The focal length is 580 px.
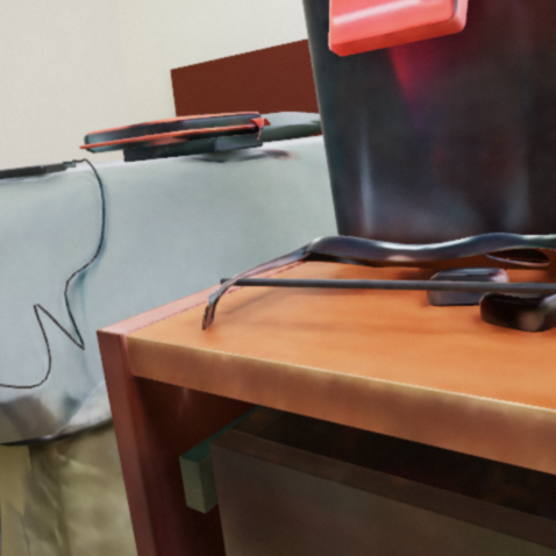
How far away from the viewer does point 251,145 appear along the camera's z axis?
2.894 feet

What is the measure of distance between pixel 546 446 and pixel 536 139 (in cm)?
14.1

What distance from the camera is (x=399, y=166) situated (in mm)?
263

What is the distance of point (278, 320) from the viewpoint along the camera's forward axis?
0.201 meters

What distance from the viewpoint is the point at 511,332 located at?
6.57 inches

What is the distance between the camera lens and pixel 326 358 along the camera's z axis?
16.2 centimetres

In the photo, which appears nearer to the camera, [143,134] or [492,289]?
[492,289]

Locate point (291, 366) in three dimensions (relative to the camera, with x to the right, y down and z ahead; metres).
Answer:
(0.004, 0.025, 0.160)

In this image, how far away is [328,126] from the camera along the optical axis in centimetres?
28.1

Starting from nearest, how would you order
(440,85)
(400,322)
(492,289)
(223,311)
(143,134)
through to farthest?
(492,289) → (400,322) → (223,311) → (440,85) → (143,134)

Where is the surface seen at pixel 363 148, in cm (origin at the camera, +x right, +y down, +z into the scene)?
(4.0, -6.0, 27.1)

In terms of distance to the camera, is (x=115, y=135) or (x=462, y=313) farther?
(x=115, y=135)

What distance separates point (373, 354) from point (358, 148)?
0.453 ft

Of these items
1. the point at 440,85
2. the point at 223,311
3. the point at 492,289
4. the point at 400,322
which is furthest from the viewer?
the point at 440,85

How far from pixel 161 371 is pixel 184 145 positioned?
2.303 ft

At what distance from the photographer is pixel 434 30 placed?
0.686 feet

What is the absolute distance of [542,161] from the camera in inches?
8.86

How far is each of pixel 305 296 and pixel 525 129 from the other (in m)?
0.107

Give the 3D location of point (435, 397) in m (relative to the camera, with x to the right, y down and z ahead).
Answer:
(0.037, 0.028, 0.136)

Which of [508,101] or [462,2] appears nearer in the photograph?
[462,2]

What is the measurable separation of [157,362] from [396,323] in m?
0.080

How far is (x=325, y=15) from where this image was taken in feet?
0.862

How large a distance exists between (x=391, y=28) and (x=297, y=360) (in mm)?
133
